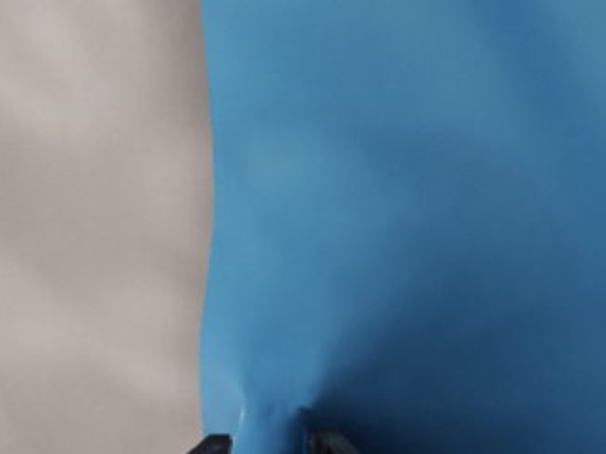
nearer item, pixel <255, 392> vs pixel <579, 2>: pixel <579, 2>
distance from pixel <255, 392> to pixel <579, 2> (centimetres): 6.0
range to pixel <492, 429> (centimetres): 12.3
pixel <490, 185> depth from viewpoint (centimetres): 10.9
